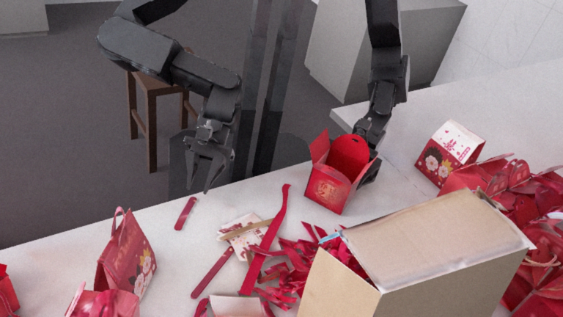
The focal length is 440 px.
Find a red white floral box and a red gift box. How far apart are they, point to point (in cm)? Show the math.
Red white floral box: at (462, 147), depth ≈ 102.9 cm
Red gift box: at (346, 158), depth ≈ 98.8 cm
Gap in the image plane ≈ 28.1 cm
Depth gap = 102.9 - 98.8 = 4.1 cm
Total distance = √(gap in the image plane² + depth gap²) = √(28.1² + 4.1²) = 28.4 cm
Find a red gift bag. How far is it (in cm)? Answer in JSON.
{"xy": [126, 260], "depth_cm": 66.8}
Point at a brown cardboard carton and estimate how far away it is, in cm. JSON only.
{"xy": [399, 256], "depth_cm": 62.5}
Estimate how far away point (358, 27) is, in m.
2.461
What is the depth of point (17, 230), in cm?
164.2
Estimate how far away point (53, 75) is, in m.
2.434
